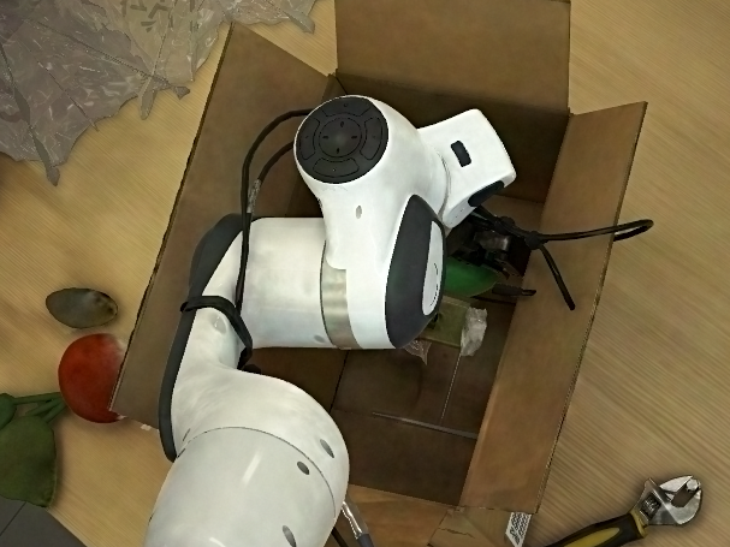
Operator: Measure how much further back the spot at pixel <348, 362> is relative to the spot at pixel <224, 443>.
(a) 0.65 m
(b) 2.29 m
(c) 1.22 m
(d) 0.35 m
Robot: a
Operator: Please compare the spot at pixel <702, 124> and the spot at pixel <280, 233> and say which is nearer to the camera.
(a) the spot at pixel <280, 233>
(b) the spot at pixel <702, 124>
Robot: a
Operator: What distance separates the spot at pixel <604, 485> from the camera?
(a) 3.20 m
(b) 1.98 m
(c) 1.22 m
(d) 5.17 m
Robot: b
